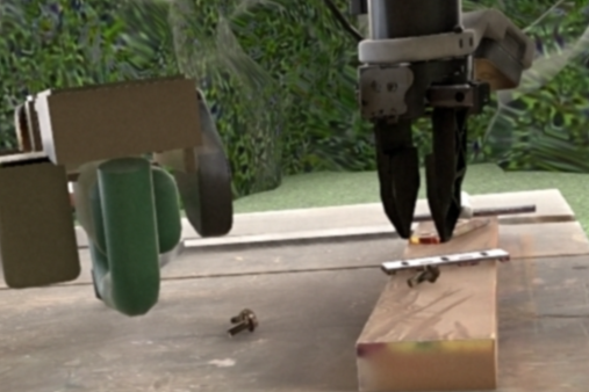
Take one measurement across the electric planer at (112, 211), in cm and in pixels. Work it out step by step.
True span ≈ 13.6 cm
Opposite edges: (97, 83), (125, 315)
Span in the image = √((125 − 97)² + (315 − 83)²) = 234 px
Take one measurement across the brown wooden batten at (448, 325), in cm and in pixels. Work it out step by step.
True span ≈ 6.5 cm
Opposite edges: (364, 325), (496, 325)
Span in the image = 496 − 364 = 132 px
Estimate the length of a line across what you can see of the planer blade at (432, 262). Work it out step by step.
True span ≈ 7.8 cm
Opposite edges: (381, 269), (507, 253)
Span in the image = √((507 − 381)² + (269 − 253)²) = 127 px
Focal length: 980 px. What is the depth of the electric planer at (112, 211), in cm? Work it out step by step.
Depth = focal length × true span / span in the image = 980 × 13.6 / 234 = 57.0 cm
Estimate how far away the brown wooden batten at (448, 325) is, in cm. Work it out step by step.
Depth = focal length × true span / span in the image = 980 × 6.5 / 132 = 48.3 cm
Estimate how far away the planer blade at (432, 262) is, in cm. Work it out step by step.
Depth = focal length × true span / span in the image = 980 × 7.8 / 127 = 60.2 cm
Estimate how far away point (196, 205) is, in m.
0.64
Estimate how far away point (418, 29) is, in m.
0.51
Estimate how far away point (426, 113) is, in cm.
56.5
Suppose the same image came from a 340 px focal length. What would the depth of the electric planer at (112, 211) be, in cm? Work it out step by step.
Depth = focal length × true span / span in the image = 340 × 13.6 / 234 = 19.8 cm
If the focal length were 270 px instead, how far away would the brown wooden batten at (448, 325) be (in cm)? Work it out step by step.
Depth = focal length × true span / span in the image = 270 × 6.5 / 132 = 13.3 cm
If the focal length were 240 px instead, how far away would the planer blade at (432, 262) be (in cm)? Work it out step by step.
Depth = focal length × true span / span in the image = 240 × 7.8 / 127 = 14.7 cm
